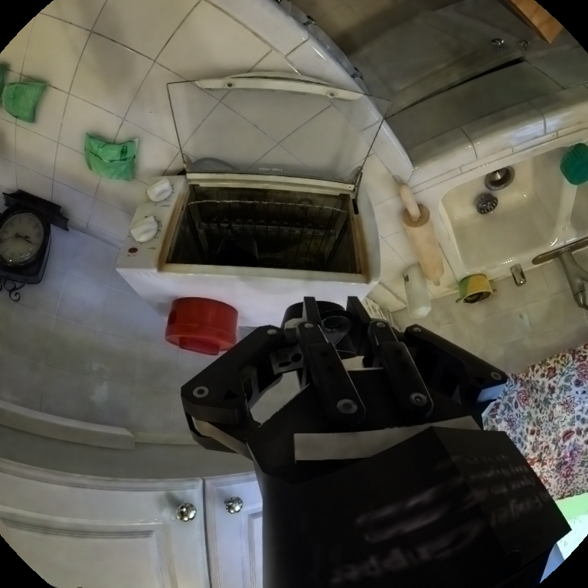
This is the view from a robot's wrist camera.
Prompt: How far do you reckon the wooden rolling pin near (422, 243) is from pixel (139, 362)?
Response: 69.7 cm.

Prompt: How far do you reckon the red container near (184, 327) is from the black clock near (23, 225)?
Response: 46.4 cm.

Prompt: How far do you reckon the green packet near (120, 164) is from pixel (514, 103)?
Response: 70.5 cm.

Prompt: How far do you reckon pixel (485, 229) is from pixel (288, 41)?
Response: 81.5 cm.

